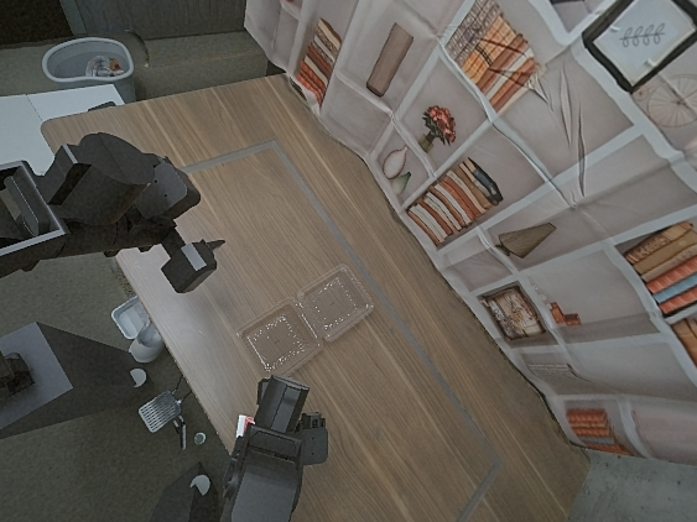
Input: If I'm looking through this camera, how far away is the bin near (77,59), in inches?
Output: 55.3 inches.
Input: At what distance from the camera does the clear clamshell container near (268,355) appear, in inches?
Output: 27.9 inches.
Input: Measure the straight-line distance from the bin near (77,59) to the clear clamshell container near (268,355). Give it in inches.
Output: 65.2 inches.
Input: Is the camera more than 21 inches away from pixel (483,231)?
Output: Yes.
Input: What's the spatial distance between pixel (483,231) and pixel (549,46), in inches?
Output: 15.2 inches.
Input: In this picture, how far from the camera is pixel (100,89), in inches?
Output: 53.0 inches.
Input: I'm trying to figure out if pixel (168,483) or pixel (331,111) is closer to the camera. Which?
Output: Pixel (331,111).
